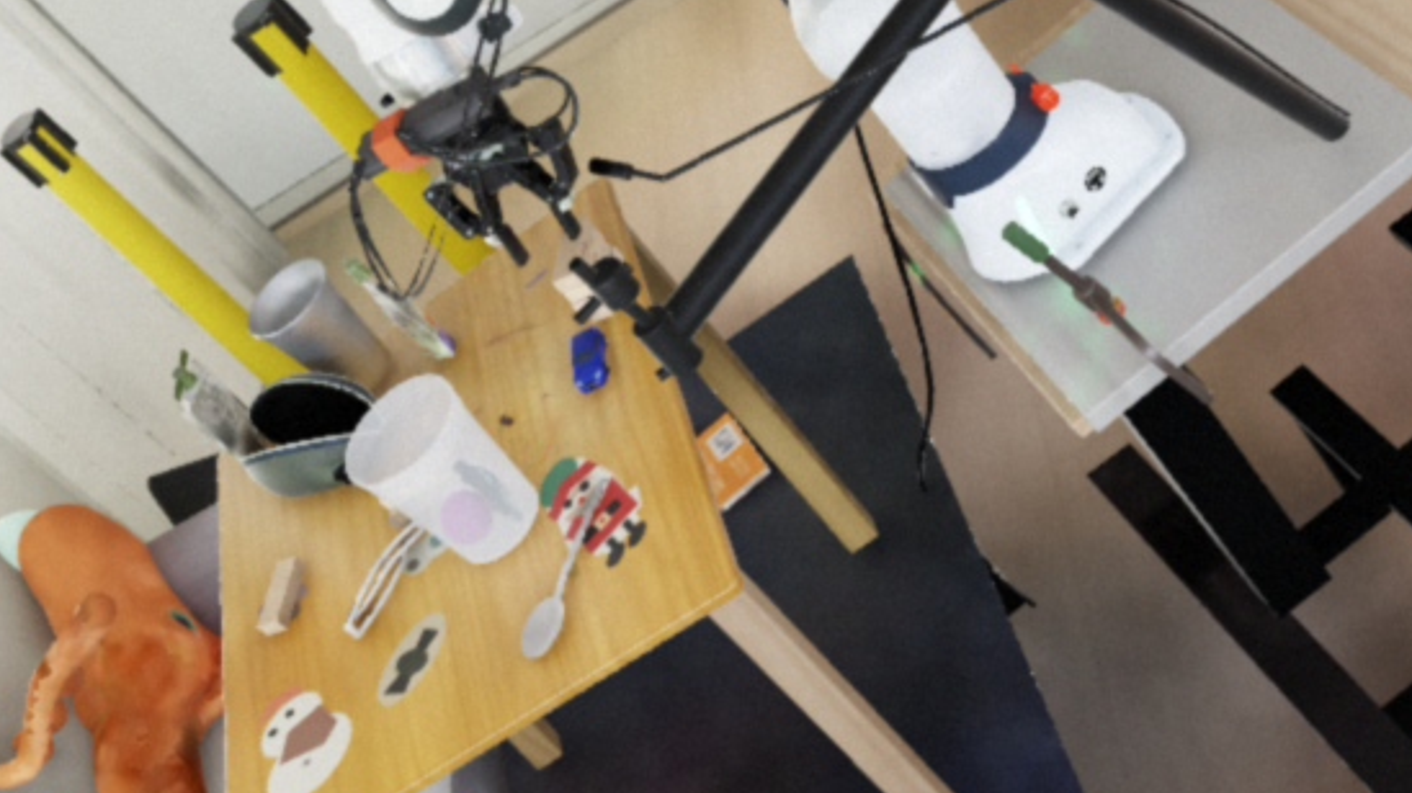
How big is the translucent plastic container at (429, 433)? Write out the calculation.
True size ≈ 16.9 cm
Edges: (373, 405), (513, 545)
Size in pixels = √((513 - 373)² + (545 - 405)²) = 198 px
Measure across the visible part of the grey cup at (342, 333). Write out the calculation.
True size ≈ 14.1 cm
Edges: (265, 286), (389, 362)
Size in pixels = √((389 - 265)² + (362 - 286)²) = 145 px
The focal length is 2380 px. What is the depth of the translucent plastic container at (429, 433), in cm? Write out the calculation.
Distance from the camera = focal length × true size / size in pixels = 2380 × 16.9 / 198 = 203.1 cm
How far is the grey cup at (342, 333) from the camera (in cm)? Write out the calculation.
Distance from the camera = focal length × true size / size in pixels = 2380 × 14.1 / 145 = 231.4 cm
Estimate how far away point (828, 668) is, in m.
2.001
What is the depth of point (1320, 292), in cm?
307.8
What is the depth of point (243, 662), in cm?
218.7
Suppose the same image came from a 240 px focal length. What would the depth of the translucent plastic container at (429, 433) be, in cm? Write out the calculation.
Distance from the camera = focal length × true size / size in pixels = 240 × 16.9 / 198 = 20.5 cm
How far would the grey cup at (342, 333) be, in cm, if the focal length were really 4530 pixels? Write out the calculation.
Distance from the camera = focal length × true size / size in pixels = 4530 × 14.1 / 145 = 440.5 cm
